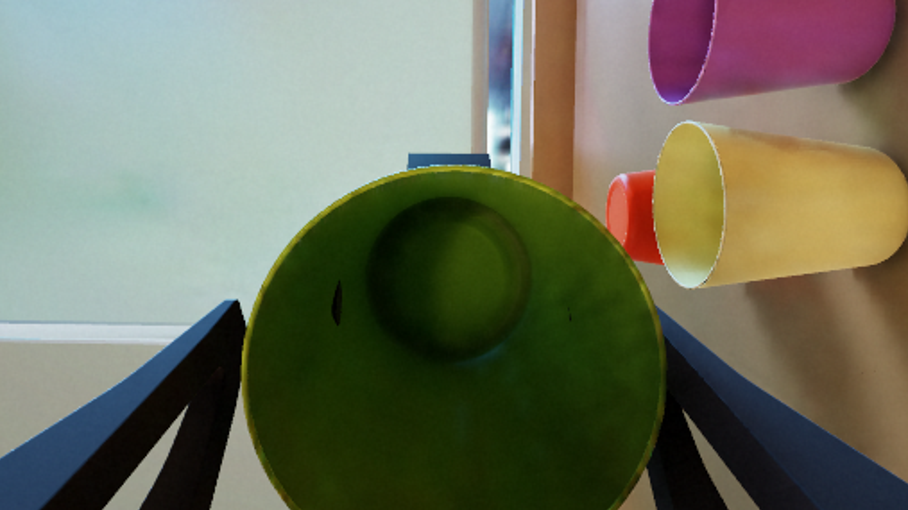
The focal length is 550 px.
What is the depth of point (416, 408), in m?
0.154
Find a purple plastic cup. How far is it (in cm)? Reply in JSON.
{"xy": [770, 42], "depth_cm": 23.5}
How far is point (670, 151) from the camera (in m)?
0.286
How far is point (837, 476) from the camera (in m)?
0.069
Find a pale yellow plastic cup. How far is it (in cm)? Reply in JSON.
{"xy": [747, 229], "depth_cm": 22.1}
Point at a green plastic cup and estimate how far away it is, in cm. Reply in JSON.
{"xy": [547, 414], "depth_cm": 13.8}
